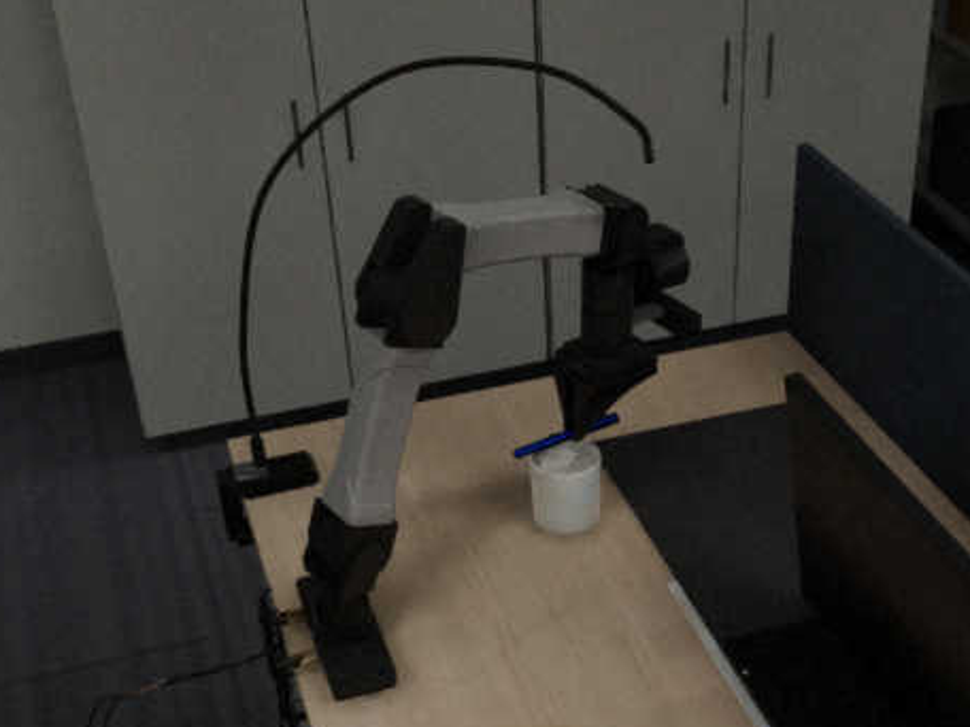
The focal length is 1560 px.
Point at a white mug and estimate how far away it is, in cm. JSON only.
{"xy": [556, 496], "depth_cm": 179.2}
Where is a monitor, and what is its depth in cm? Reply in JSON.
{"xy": [875, 549], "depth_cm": 143.7}
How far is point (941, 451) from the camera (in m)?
1.87
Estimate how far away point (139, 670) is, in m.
2.76
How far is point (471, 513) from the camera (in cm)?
186.9
